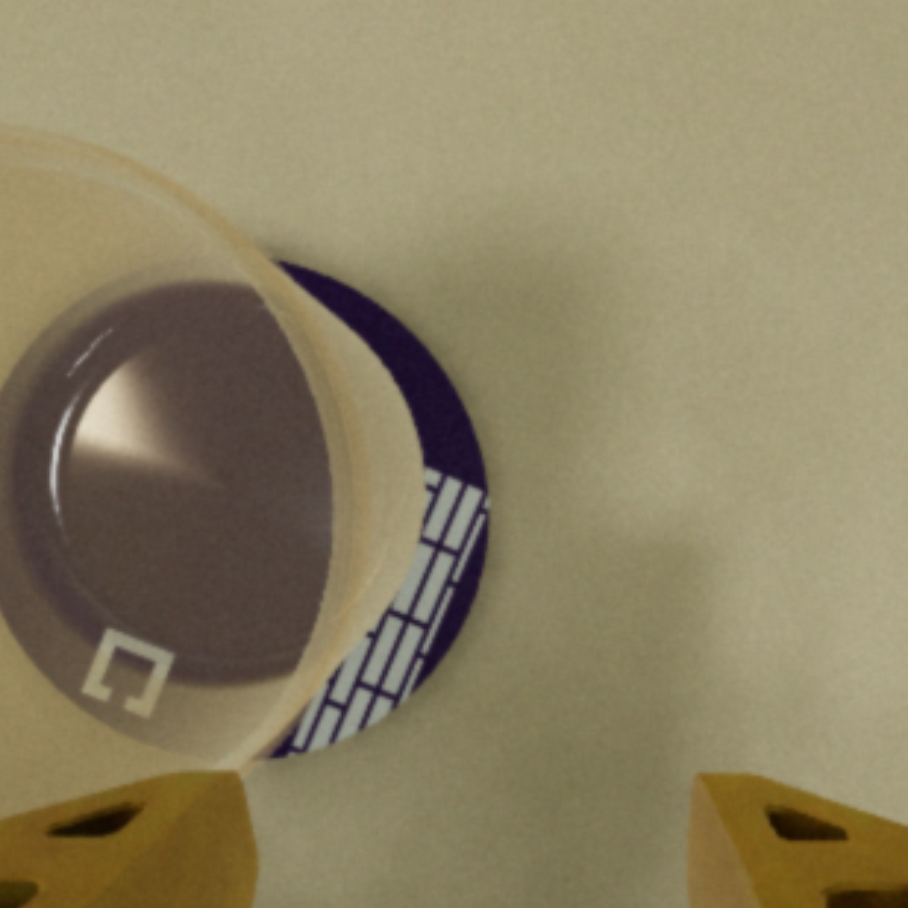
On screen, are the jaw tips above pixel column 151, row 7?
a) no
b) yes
a
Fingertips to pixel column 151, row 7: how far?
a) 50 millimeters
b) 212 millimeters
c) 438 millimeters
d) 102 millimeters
b
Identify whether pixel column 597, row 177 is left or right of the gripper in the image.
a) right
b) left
a
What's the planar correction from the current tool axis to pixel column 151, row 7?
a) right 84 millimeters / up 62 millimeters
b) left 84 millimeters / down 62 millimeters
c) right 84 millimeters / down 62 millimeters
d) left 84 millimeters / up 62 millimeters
d
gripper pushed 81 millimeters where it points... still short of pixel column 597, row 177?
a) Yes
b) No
a
